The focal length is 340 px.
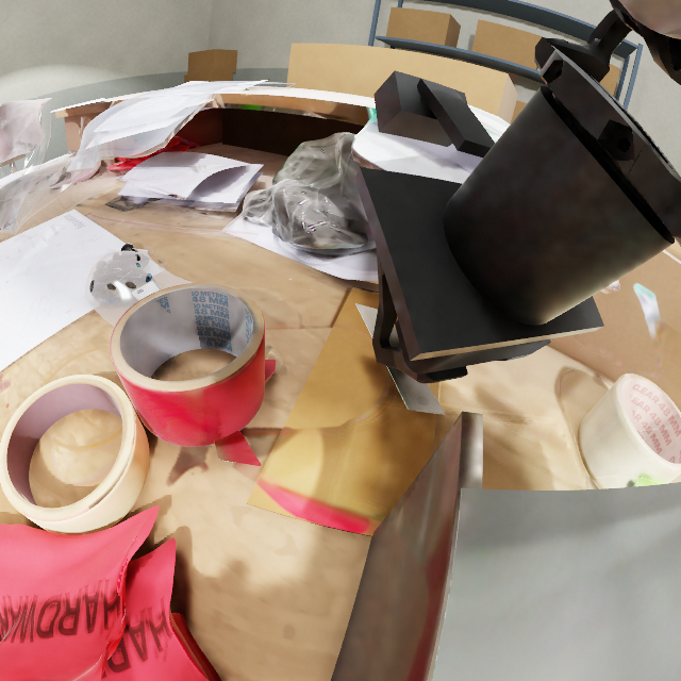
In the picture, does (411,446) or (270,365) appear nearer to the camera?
(411,446)

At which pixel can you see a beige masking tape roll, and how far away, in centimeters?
(30,415), 14.3 centimeters

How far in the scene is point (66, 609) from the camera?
0.074 metres

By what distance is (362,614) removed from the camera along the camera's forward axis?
0.103m

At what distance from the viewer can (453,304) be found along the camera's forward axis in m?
0.093

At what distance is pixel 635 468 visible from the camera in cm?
15.4

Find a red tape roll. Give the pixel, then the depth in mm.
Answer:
(137,330), 182 mm

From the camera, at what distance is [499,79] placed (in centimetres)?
55.4

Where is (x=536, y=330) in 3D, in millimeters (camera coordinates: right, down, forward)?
(65, -3, 101)

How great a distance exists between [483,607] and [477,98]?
873 mm

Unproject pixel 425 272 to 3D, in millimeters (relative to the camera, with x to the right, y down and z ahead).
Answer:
(24, -19, 94)

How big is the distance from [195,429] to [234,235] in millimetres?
260

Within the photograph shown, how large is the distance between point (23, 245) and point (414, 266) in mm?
507

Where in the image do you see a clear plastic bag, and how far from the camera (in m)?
[159,125], 0.323 m

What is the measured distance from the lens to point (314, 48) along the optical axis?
0.703m

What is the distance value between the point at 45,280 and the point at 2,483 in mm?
250

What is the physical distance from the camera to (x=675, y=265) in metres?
0.184

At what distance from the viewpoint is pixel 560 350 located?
28.7 centimetres

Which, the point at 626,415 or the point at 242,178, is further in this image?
the point at 242,178

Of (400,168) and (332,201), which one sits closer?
(400,168)
